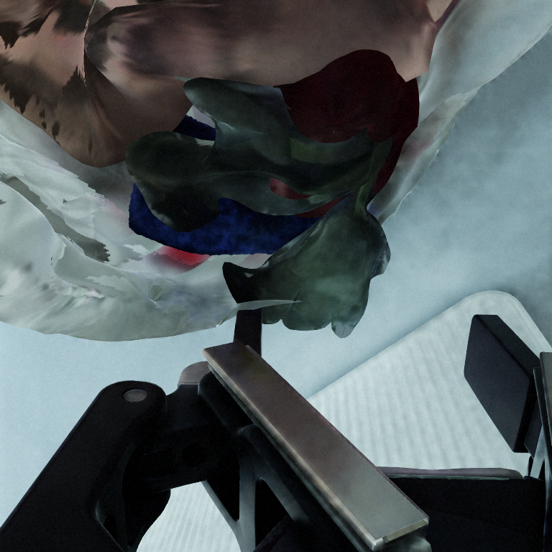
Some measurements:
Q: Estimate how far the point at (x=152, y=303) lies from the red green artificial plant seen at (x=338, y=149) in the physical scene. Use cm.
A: 9.4 centimetres.
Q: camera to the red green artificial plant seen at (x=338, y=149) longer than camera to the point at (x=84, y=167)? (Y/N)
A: N.
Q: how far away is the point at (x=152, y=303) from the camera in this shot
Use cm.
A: 22.4 centimetres.
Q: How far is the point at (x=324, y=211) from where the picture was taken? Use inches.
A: 9.0 inches.
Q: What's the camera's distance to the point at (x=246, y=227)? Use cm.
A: 26.8 centimetres.
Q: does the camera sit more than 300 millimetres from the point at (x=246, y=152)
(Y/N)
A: N.
